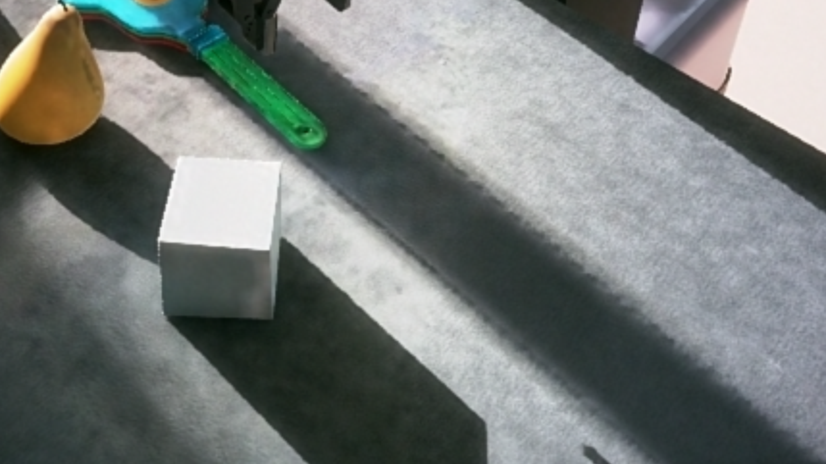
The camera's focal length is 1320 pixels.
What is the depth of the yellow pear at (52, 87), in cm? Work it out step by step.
Actual size ≈ 8.3 cm
Endpoints: (13, 137), (88, 44)
Apparent size = √((88 − 13)² + (137 − 44)²) = 119 px
Depth = focal length × actual size ÷ apparent size = 1320 × 8.3 ÷ 119 = 92.1 cm
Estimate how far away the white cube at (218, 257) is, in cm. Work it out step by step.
Actual size ≈ 9.8 cm
Endpoints: (215, 317), (223, 159)
Apparent size = √((223 − 215)² + (317 − 159)²) = 158 px
Depth = focal length × actual size ÷ apparent size = 1320 × 9.8 ÷ 158 = 81.9 cm
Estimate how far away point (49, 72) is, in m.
0.892
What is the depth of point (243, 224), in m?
0.793
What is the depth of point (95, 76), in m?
0.914
